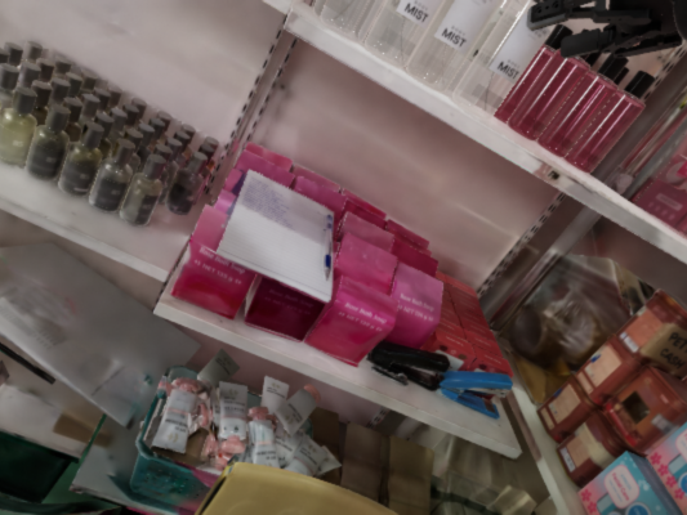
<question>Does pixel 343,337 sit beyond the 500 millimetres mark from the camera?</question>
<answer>yes</answer>
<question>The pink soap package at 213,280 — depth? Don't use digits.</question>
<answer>six hundred eighteen millimetres</answer>
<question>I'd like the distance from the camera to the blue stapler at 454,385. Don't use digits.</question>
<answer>seven hundred fifty-nine millimetres</answer>
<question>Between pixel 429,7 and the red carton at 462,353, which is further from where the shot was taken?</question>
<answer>the red carton at 462,353</answer>
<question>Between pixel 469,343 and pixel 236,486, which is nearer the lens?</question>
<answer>pixel 236,486</answer>
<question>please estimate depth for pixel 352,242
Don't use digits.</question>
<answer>seven hundred thirty-nine millimetres</answer>
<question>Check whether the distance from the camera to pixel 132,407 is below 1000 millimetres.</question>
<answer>yes</answer>
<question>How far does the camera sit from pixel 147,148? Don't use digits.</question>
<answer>seven hundred sixty-nine millimetres</answer>
